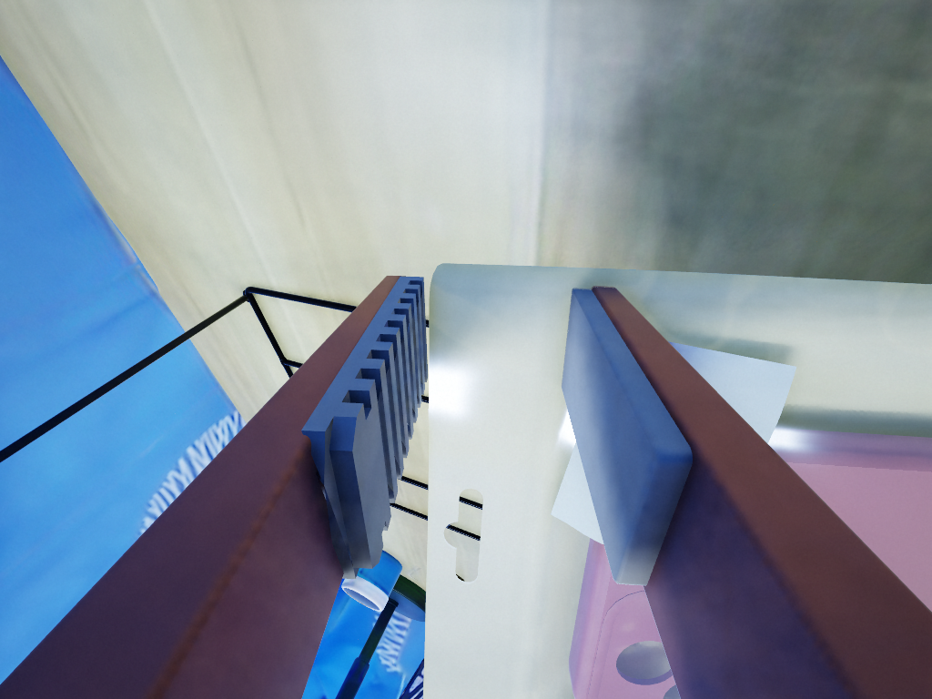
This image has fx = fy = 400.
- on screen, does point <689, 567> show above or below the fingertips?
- Point <689, 567> appears below the fingertips in the 2D image.
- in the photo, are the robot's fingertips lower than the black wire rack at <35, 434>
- No.
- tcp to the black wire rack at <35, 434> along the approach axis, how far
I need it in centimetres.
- 6.9 cm in the pointing direction.
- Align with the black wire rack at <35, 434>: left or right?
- Left, that's it.
